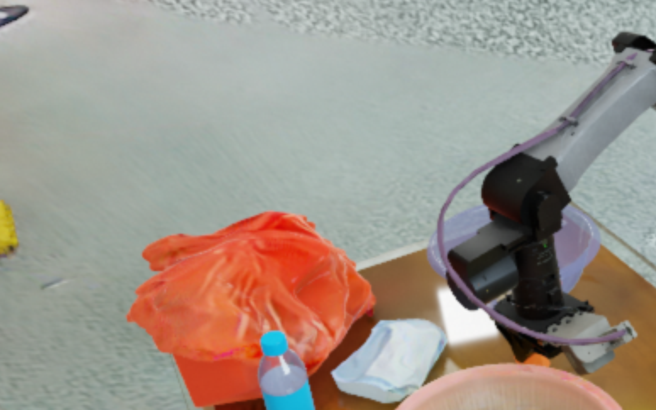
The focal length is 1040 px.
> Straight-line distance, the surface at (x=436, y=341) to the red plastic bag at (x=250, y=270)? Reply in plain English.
Straight line: 0.27 m.
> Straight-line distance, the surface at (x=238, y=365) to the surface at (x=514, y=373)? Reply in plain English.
Straight line: 0.34 m.
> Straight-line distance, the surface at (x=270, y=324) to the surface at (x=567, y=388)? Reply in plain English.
Straight line: 0.36 m.
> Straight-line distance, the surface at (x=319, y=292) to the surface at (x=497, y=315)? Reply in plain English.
Straight line: 0.29 m.
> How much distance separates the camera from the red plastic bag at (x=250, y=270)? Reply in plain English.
About 1.33 m.
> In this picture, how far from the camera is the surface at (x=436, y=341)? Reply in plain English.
The depth is 1.38 m.
